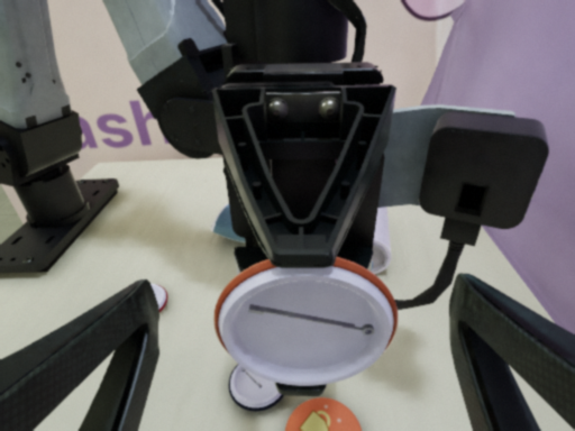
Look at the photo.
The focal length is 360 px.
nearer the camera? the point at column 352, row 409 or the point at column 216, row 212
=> The point at column 352, row 409
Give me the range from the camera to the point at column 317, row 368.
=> Around 10.8 cm
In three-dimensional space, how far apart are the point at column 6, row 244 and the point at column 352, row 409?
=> Around 41.5 cm
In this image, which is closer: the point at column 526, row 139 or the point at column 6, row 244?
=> The point at column 526, row 139
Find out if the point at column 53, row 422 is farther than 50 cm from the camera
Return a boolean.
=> False
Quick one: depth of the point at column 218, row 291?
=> Around 35.0 cm
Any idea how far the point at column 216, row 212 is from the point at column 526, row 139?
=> Around 39.1 cm
